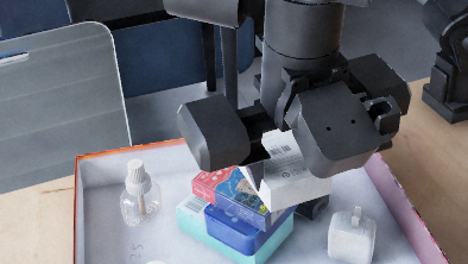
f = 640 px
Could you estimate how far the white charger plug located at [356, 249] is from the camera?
approximately 24.0 in
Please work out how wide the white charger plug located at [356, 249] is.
approximately 1.7 in
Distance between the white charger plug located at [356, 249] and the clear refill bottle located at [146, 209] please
approximately 8.5 in
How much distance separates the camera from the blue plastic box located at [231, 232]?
approximately 23.8 in
